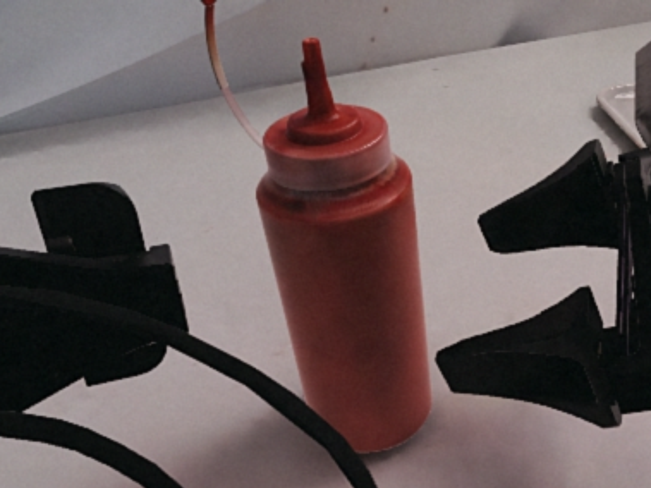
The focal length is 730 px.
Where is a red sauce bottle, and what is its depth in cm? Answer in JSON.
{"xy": [365, 380], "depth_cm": 35.4}
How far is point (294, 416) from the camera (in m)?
0.106
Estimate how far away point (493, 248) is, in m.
0.387
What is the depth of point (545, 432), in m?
0.396
